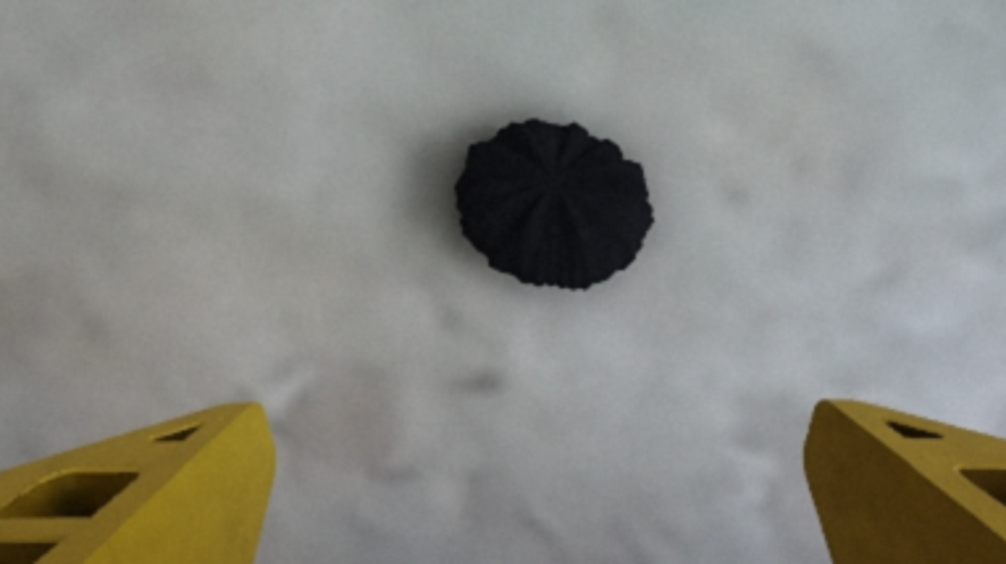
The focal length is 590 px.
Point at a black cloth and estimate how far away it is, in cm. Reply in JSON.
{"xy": [547, 216], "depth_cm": 16.7}
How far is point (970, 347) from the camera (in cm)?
19.0
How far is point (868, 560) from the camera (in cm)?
7.5
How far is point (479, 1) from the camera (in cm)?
17.5
